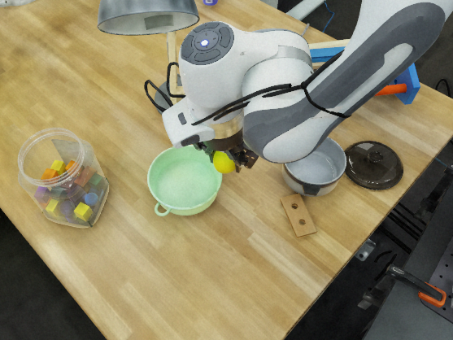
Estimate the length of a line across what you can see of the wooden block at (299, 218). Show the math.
True span ≈ 9.1 cm
Endpoints: (289, 195), (307, 235)
Span in pixels = √((307 - 289)² + (235 - 195)²) = 44 px
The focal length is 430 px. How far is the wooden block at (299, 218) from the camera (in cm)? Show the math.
Distance from the camera = focal length · true span / span in pixels = 430 · 9.1 / 44 = 88.9 cm
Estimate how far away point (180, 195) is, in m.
0.913
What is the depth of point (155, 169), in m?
0.918
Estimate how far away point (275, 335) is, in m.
0.745
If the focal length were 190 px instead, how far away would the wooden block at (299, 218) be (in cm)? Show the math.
Distance from the camera = focal length · true span / span in pixels = 190 · 9.1 / 44 = 39.3 cm
